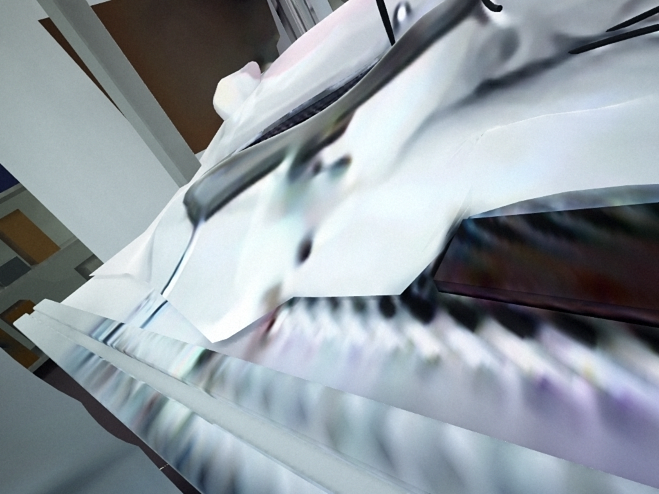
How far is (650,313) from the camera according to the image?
0.082 metres

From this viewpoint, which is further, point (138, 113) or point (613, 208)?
point (138, 113)

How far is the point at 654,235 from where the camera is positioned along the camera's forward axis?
0.096 meters

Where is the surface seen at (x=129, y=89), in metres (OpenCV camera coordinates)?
(-0.265, -0.209, 0.465)

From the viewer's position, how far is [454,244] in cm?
13.5

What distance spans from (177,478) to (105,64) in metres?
1.109

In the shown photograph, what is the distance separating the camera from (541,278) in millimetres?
103

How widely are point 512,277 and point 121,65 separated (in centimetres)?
54.1

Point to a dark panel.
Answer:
(573,279)

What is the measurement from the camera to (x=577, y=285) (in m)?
0.095

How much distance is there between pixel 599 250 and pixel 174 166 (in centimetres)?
52.6

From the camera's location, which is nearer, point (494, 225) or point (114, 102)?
point (494, 225)

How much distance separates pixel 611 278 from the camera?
0.092 metres

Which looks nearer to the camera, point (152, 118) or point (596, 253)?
point (596, 253)

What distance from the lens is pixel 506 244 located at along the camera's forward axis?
121mm

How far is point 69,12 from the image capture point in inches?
16.50

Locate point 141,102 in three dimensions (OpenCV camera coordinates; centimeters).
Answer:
(-25.5, -19.6, 47.5)
